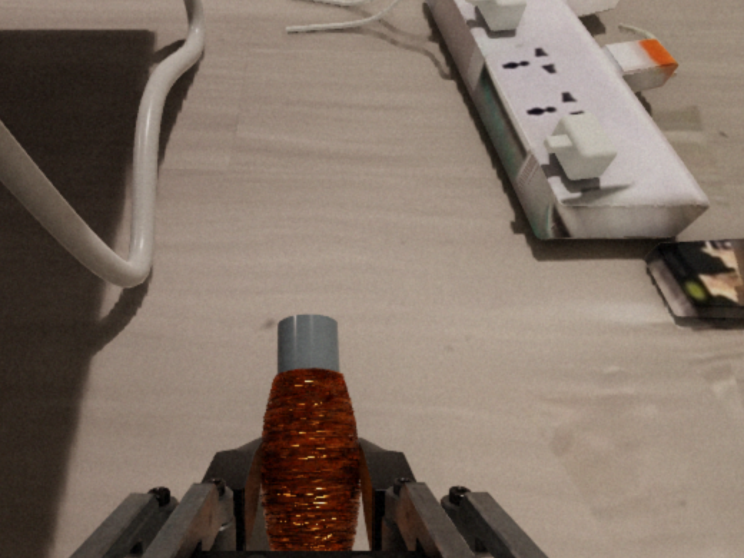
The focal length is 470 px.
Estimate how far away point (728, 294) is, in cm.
28.9
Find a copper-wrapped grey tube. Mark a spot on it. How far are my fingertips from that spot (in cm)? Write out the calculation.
Where the fingertips would meet: pixel (310, 445), depth ~ 18.3 cm
Copper-wrapped grey tube: pixel (305, 472), depth ~ 15.3 cm
Forward = object depth - fingertip depth = 15.3 - 18.3 = -3.0 cm
Right of the fingertips ~ -0.2 cm
Down from the fingertips ~ 0.1 cm
Straight-line distance = sqrt(forward**2 + right**2 + down**2) = sqrt((-3.0)**2 + (-0.2)**2 + 0.1**2) = 3.0 cm
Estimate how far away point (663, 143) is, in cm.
32.2
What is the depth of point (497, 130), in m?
0.366
